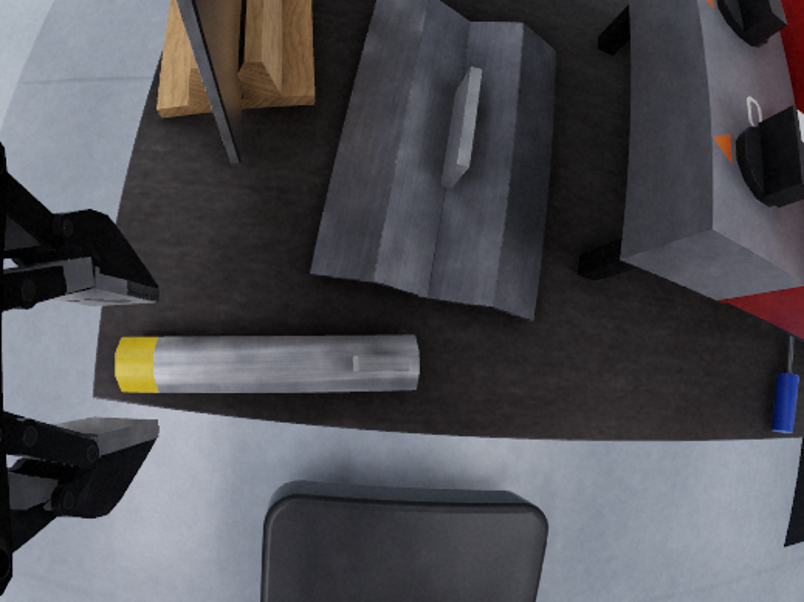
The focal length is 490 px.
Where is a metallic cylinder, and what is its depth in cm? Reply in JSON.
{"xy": [236, 356], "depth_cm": 19.3}
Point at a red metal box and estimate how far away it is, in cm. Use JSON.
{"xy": [731, 84], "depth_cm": 14.5}
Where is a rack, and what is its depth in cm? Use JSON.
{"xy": [287, 79], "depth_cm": 21.7}
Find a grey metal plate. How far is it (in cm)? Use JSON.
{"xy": [445, 118], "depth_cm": 23.2}
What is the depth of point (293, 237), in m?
0.223
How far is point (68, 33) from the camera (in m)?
1.006
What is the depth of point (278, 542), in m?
0.828
